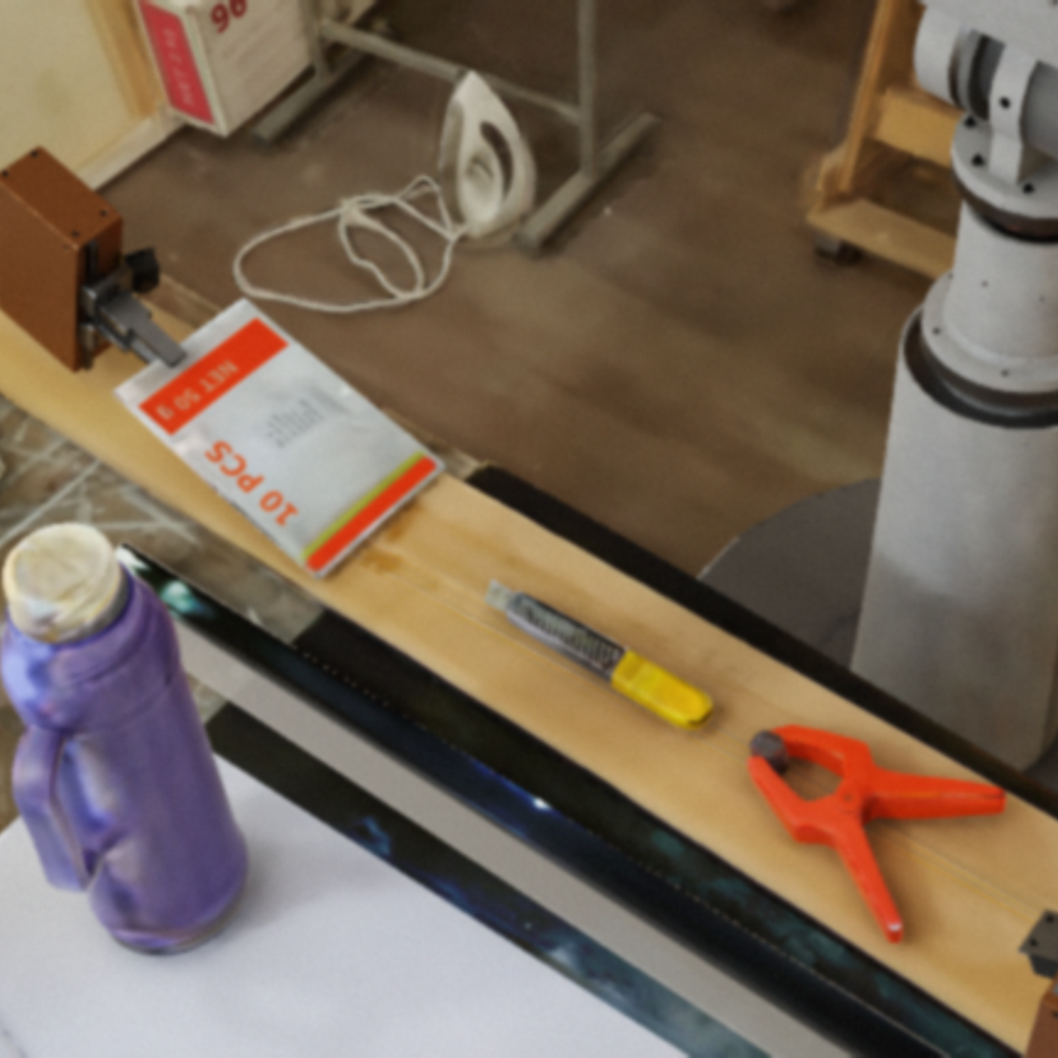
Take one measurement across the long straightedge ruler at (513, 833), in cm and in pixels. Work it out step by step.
Actual size ≈ 5.2 cm
Opposite edges: (490, 871), (535, 798)
Size in the image = √((535 - 490)² + (871 - 798)²) = 86 px
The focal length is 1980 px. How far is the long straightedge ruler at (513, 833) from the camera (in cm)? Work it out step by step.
Depth = focal length · actual size / size in the image = 1980 · 5.2 / 86 = 119.7 cm
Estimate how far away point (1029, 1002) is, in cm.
111.3
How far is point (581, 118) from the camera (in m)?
2.650
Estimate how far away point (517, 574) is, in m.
1.348
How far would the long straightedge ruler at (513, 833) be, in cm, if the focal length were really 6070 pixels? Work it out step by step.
Depth = focal length · actual size / size in the image = 6070 · 5.2 / 86 = 367.0 cm
